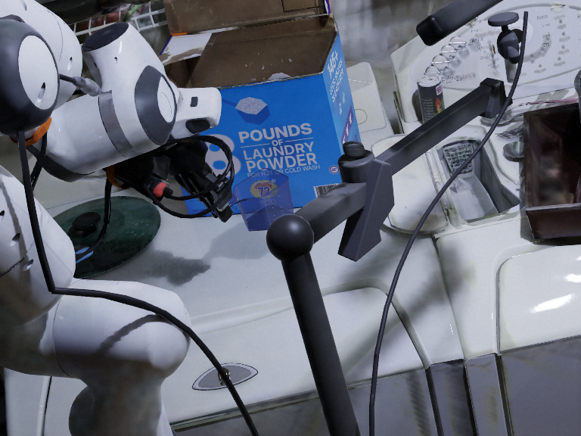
### How far away from the viewer does pixel (123,288) sit? Roughly is fine. Don't use digits.
one hundred eighteen centimetres

### which one is more distant pixel (430,189) or pixel (131,425)
pixel (430,189)

### How much depth separates pixel (99,138) from pixel (327,278)? Roughly is fine. Don't use digits.
thirty centimetres

### Report the depth value at pixel (35,391). Roughly is fine. Don't use digits.
one hundred sixty-five centimetres

### distance camera pixel (442,374)
Roughly is fine. Don't use digits.
one hundred sixty centimetres

### Not the pixel distance, the real one: how far is pixel (442,374) from pixel (99,138)? Roughly is fine. Don't use digits.
sixty-one centimetres

### need distance pixel (123,288) to pixel (131,425)
Roughly is fine. Don't use digits.
seventeen centimetres

